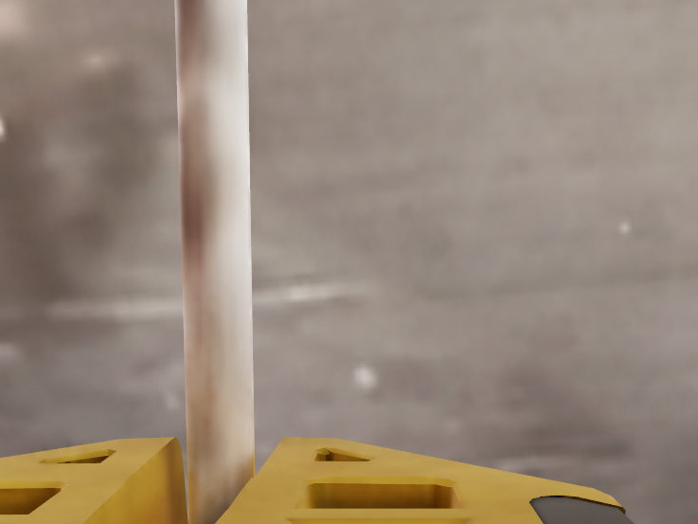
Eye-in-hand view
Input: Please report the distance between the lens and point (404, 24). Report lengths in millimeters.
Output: I'd say 227 millimeters.
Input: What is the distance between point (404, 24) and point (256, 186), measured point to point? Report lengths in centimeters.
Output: Somewhere around 5.1 centimeters.
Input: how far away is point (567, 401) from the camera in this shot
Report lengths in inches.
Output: The camera is 10.0 inches from point (567, 401).
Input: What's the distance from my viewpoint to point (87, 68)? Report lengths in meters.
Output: Roughly 0.238 meters.
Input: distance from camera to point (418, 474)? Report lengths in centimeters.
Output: Approximately 7.8 centimeters.
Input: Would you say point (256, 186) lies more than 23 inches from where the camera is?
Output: No.
